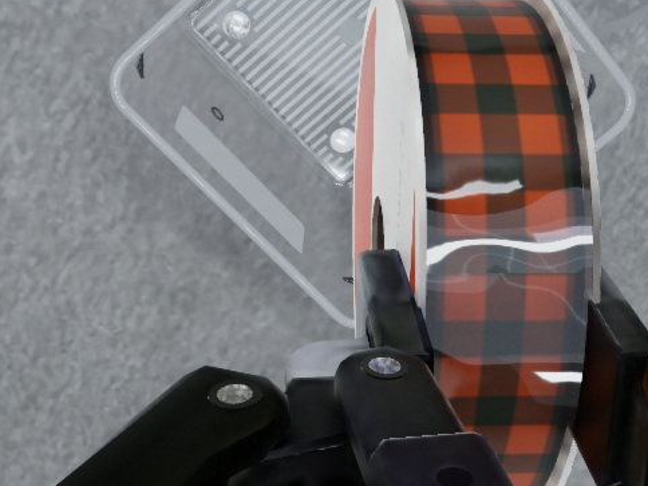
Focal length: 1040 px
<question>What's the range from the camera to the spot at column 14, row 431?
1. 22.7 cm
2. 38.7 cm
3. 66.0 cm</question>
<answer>2.</answer>
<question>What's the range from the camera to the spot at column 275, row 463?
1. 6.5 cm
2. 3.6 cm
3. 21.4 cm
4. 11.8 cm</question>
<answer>4.</answer>
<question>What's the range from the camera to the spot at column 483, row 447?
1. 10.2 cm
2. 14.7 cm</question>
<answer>1.</answer>
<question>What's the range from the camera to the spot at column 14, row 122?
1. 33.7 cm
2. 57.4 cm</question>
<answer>1.</answer>
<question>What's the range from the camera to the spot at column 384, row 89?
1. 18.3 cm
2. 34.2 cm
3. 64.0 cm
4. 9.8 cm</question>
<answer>1.</answer>
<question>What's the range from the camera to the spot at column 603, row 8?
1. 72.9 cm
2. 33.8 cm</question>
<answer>2.</answer>
